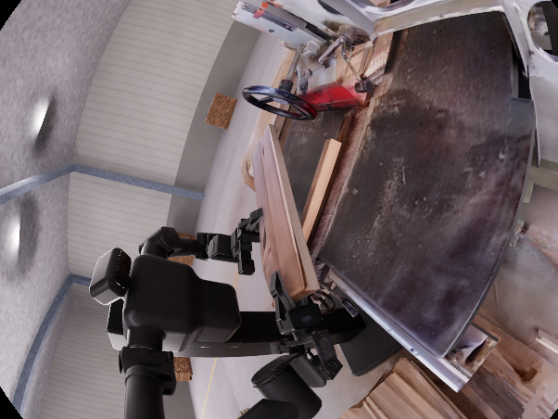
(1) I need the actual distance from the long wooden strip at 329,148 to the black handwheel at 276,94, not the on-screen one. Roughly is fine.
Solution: roughly 0.20 meters
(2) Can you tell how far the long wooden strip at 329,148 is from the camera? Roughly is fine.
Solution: About 0.59 meters.
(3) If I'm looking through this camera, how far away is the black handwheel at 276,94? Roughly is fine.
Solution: I'd estimate 0.51 meters.
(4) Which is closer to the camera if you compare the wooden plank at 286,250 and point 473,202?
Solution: Point 473,202 is nearer.
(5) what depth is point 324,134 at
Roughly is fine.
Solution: Somewhere near 0.73 meters.
